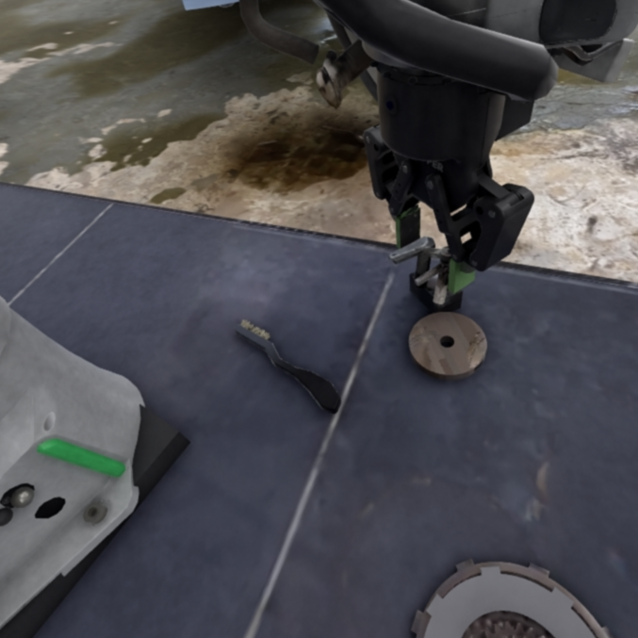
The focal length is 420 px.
Query: Say the depth of the small brown metal disc at (463, 362).
A) 34.0 centimetres
B) 17.2 centimetres
Result: A)
Query: Estimate depth: the single grey clutch ring at (446, 629).
A) 12.8 centimetres
B) 6.7 centimetres
C) 24.3 centimetres
Result: C)
Query: Depth of the grey metal mechanism at (421, 280) from the viewer?
A) 95.9 centimetres
B) 160.5 centimetres
C) 34.2 centimetres
D) 57.3 centimetres
Result: C)
Query: the camera and the black handled wire brush at (320, 396) less than 20 centimetres apart?
A) No
B) Yes
Result: A)
Query: Work out how far pixel (139, 496) is from the camera's viewpoint.
A) 60.4 centimetres
B) 32.5 centimetres
Result: B)
Query: Could you tell me how far apart pixel (139, 496) and the small brown metal disc at (463, 362) really are?
A) 27.1 centimetres
B) 12.8 centimetres
Result: A)
Query: For this image, determine the depth of pixel (445, 419).
A) 32.4 centimetres
B) 138.9 centimetres
C) 15.7 centimetres
D) 67.1 centimetres
Result: A)
Query: Okay, pixel (173, 143) versus pixel (25, 189): which one's closer to the camera?
A) pixel (173, 143)
B) pixel (25, 189)
Result: B)
